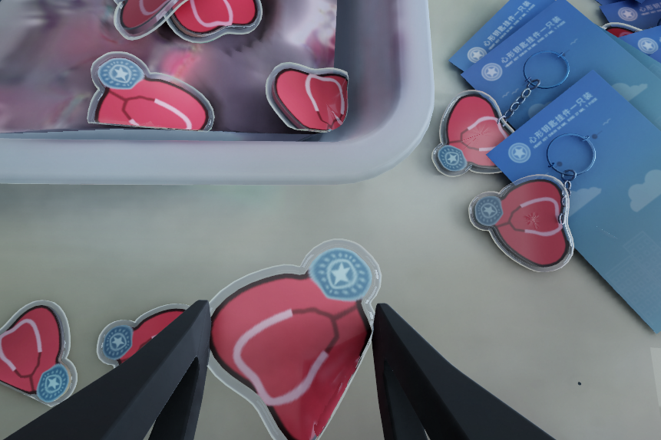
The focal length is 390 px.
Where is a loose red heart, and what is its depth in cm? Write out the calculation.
Location: (298, 313)
Edge pixels: (239, 395), (379, 269)
Apparent span = √((379 - 239)² + (395 - 269)²) = 188 px
Real span ≈ 5.2 cm
Distance = focal length × real span / apparent span = 390 × 5.2 / 188 = 10.8 cm
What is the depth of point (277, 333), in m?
0.11
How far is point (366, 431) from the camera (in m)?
0.20
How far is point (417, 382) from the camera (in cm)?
7.3
